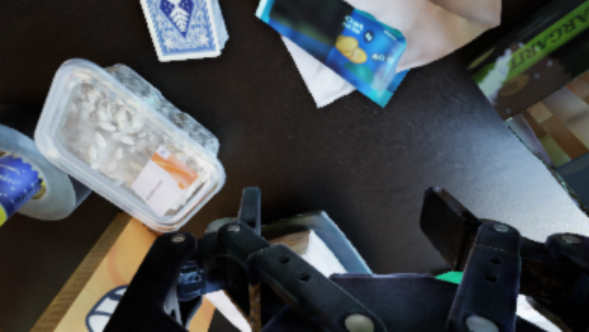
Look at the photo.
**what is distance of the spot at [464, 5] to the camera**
around 0.300 m

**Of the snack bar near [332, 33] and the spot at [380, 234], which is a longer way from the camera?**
the spot at [380, 234]

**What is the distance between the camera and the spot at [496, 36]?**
around 0.311 m

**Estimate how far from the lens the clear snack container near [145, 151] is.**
around 0.335 m

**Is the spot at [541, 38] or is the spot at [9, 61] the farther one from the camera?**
the spot at [9, 61]

